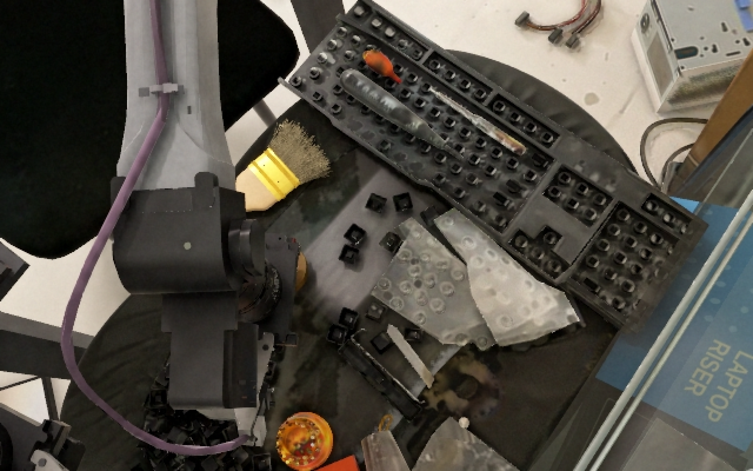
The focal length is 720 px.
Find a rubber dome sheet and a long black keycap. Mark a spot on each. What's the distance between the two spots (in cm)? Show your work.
Rubber dome sheet: pixel (446, 302), depth ~ 69.8 cm
Long black keycap: pixel (359, 360), depth ~ 69.4 cm
Offset across the image ~ 10.2 cm
Depth offset = 69.8 - 69.4 = 0.4 cm
Straight-line distance = sqrt(offset across the image**2 + depth offset**2) = sqrt(10.2**2 + 0.4**2) = 10.2 cm
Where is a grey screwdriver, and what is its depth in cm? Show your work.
Location: (421, 131)
Opposite edges: (341, 74), (462, 159)
Apparent size = sqrt((462 - 341)**2 + (159 - 74)**2) = 148 px
Real size ~ 15.2 cm
Distance from the camera = focal length * real size / apparent size = 720 * 15.2 / 148 = 73.9 cm
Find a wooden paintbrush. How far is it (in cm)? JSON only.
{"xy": [285, 152], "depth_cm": 74.3}
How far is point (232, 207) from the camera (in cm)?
44.9
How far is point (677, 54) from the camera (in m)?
1.086
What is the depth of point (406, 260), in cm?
71.2
